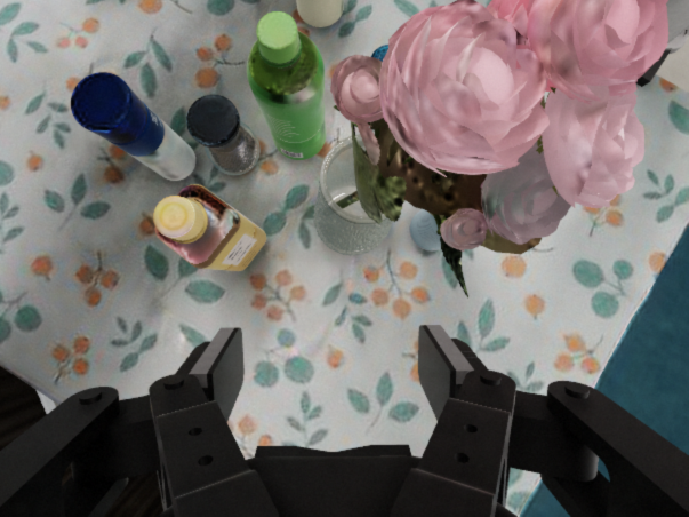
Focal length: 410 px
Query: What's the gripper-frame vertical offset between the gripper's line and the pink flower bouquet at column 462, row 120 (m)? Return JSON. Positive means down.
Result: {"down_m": -0.083}
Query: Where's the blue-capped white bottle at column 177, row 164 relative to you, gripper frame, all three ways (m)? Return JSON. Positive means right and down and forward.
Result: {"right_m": -0.164, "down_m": -0.070, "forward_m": 0.315}
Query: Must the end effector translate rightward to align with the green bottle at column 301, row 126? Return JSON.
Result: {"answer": false}
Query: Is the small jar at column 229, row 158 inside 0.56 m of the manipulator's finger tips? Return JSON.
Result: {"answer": true}
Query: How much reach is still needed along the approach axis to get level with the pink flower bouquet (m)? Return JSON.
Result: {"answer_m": 0.015}
